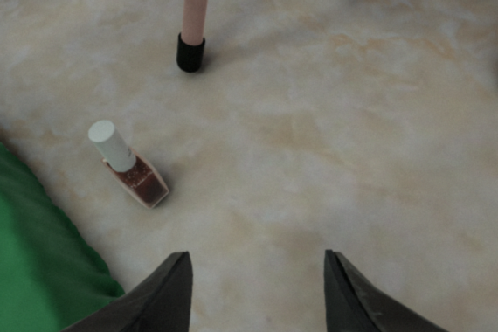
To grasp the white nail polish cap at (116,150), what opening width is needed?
Width-wise, the white nail polish cap at (116,150) comes in at 1.6 centimetres.
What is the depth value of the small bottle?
The z-distance from the camera to the small bottle is 27.6 centimetres.
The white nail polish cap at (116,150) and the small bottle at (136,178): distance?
distance from the white nail polish cap at (116,150) to the small bottle at (136,178) is roughly 2.3 centimetres
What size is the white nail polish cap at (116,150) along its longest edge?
The span of the white nail polish cap at (116,150) along its longest direction is 3.3 centimetres.
